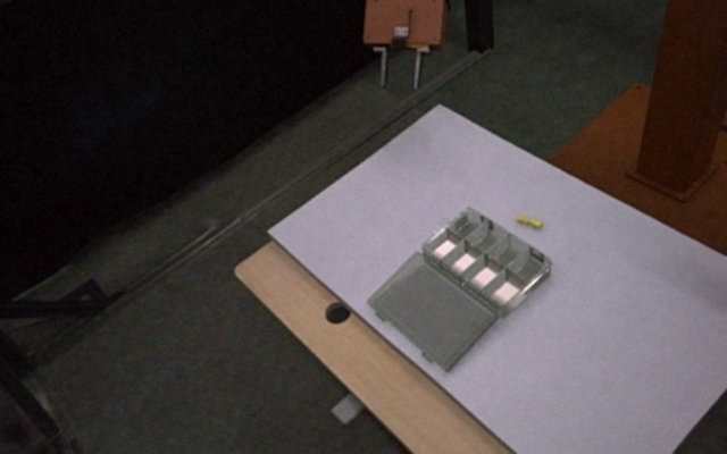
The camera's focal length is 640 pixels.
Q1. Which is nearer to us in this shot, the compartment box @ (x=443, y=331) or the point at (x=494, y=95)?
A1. the compartment box @ (x=443, y=331)

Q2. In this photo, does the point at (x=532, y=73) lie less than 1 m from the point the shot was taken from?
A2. no

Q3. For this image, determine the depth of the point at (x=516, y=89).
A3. approximately 2.47 m

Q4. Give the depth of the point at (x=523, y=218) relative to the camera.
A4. approximately 1.21 m

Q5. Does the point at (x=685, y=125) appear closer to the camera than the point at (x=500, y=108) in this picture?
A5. yes

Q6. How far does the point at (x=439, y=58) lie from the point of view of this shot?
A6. approximately 2.69 m

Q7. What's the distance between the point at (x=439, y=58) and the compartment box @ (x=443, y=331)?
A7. approximately 1.84 m

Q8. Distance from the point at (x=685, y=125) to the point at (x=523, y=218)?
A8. approximately 0.60 m

